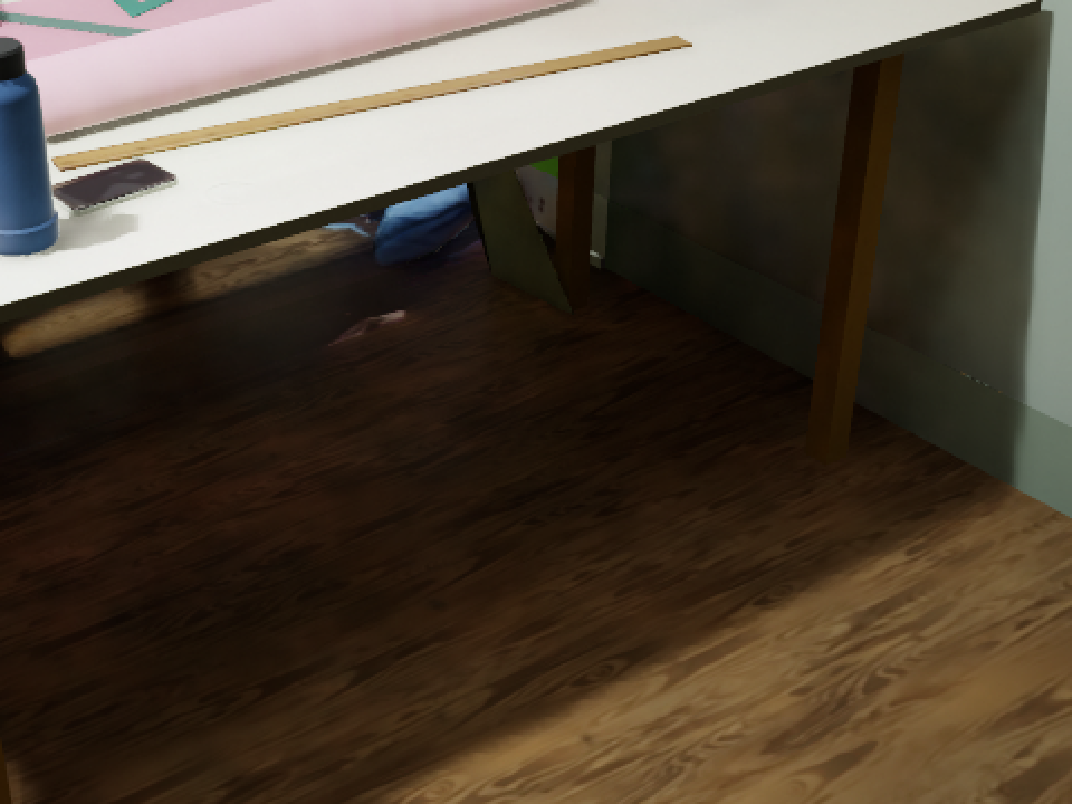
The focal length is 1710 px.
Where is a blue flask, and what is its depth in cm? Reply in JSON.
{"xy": [1, 224], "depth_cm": 201.3}
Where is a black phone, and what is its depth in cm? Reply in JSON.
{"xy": [117, 182], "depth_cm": 219.5}
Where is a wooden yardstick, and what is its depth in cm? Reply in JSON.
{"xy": [420, 90], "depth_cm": 246.3}
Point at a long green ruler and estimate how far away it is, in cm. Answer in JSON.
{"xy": [130, 32], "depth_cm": 271.6}
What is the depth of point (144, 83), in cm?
238.0
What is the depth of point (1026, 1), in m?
2.754
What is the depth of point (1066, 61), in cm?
279.6
